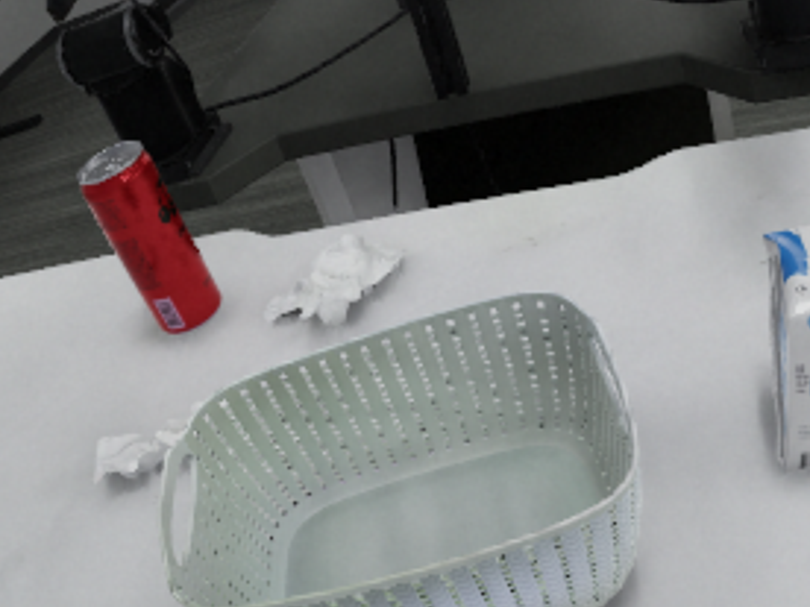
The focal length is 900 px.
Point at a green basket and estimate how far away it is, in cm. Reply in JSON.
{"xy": [538, 514], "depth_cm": 44.1}
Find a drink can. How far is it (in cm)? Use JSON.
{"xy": [180, 280], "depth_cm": 64.5}
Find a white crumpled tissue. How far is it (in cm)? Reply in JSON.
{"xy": [330, 291], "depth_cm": 62.3}
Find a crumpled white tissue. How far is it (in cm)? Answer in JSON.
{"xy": [385, 262], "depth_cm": 64.8}
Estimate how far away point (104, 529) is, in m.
0.525
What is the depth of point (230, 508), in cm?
44.3
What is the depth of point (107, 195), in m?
0.594
